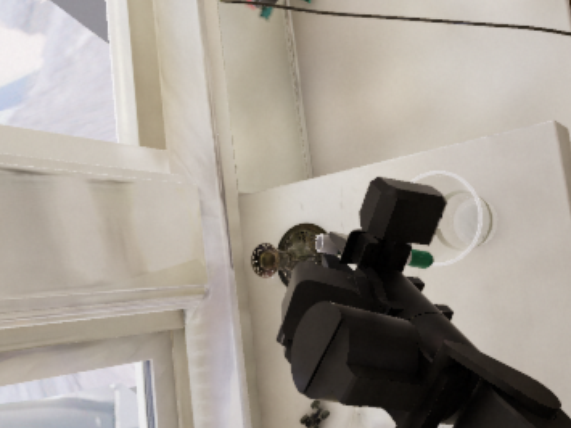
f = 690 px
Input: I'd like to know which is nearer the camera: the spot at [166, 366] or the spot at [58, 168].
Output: The spot at [58, 168] is nearer the lens.
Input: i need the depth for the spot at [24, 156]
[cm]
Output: Around 74.1 centimeters.
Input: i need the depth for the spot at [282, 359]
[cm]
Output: The camera is 91.5 centimeters from the spot at [282, 359].
